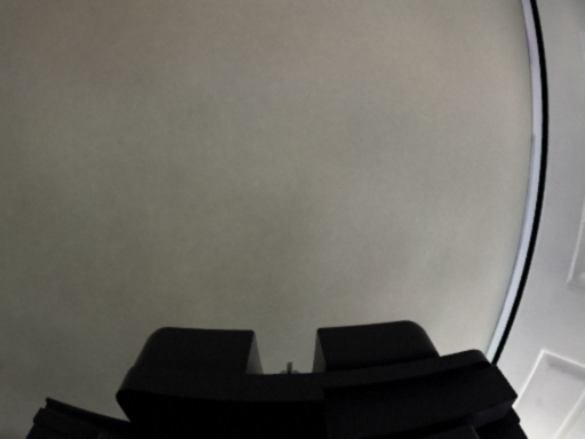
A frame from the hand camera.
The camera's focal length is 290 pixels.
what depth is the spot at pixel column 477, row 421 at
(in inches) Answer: 1.2 in
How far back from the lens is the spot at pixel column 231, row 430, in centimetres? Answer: 3.9 cm
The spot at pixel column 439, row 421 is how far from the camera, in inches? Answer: 1.1 in
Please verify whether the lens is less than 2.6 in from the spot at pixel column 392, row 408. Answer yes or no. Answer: yes
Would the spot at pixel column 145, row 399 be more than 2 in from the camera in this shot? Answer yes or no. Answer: no
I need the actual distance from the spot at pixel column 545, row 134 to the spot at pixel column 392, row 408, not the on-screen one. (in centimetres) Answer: 76.4 cm
